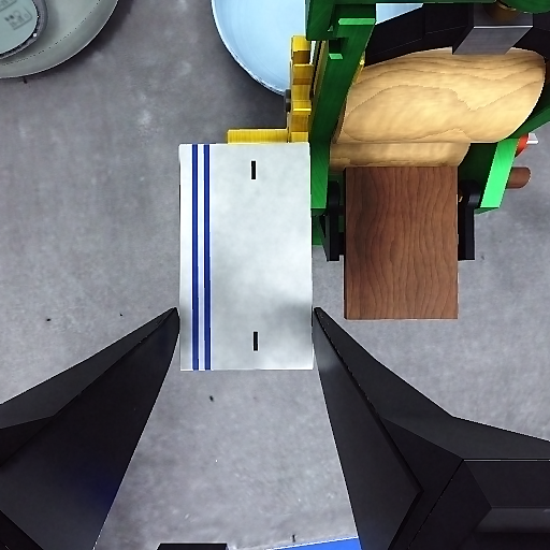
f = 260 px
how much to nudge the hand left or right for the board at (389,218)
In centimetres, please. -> Right by 8.2cm
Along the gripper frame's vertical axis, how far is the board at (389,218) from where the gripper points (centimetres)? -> Up by 2.4cm
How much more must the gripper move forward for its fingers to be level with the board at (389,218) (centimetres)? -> Approx. 6.6cm
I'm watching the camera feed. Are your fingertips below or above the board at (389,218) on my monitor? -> Below
